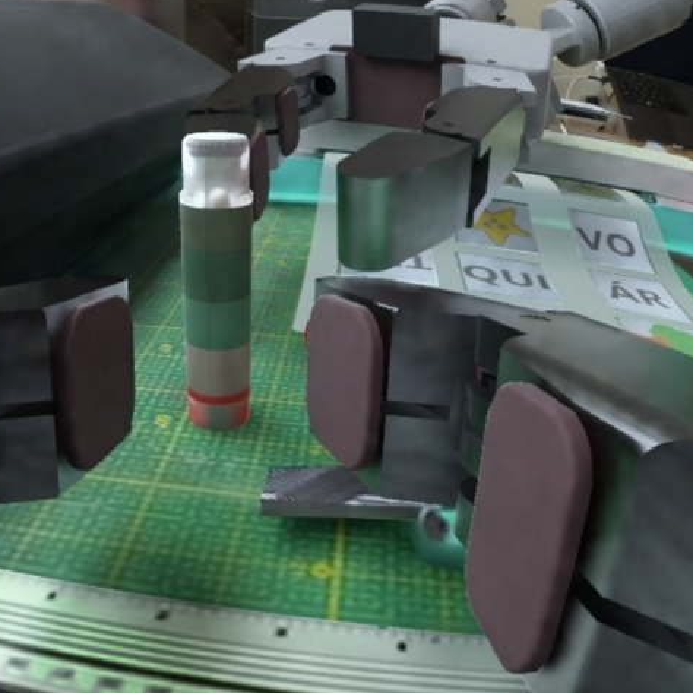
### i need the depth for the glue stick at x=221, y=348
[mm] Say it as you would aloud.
One hundred eighty-eight millimetres.

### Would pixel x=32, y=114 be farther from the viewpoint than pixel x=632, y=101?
No.

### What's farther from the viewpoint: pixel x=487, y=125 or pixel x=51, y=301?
Pixel x=487, y=125.

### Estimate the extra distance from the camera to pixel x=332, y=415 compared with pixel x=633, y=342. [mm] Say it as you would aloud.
Forty-one millimetres.

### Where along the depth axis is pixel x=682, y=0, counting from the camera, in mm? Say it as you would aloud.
Five hundred sixty-eight millimetres.

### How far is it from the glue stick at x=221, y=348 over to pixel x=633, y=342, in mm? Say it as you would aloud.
One hundred twenty-four millimetres.

